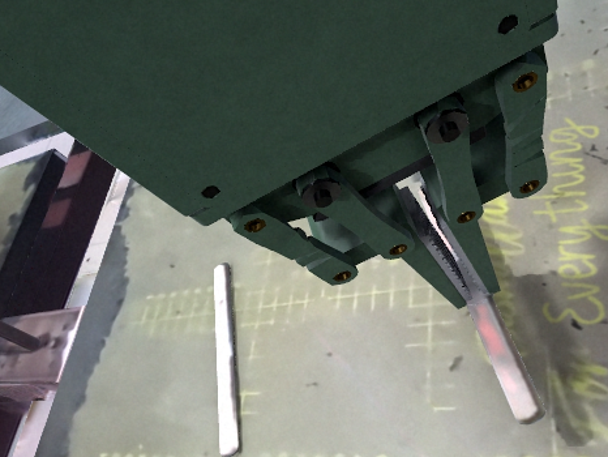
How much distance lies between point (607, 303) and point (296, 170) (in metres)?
0.18

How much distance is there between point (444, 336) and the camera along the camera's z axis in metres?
0.28

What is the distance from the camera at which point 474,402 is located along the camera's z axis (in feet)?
0.84

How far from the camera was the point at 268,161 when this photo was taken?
13.5 centimetres

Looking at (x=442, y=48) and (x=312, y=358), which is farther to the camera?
(x=312, y=358)

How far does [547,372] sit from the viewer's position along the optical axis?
0.25m

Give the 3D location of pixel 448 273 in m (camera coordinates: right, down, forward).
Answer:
(0.054, 0.017, 0.224)

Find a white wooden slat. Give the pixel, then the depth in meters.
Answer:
(223,393), 0.324 meters

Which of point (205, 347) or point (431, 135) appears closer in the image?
point (431, 135)

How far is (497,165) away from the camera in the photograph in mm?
179

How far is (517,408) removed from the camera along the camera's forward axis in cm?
21.7

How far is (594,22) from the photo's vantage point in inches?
13.32

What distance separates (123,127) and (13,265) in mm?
481

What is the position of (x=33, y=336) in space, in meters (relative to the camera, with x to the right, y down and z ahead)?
(-0.213, 0.085, 0.465)

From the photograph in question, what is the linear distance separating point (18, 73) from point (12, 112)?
2.232 feet

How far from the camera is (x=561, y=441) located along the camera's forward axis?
0.23 m

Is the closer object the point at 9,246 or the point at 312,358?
the point at 312,358
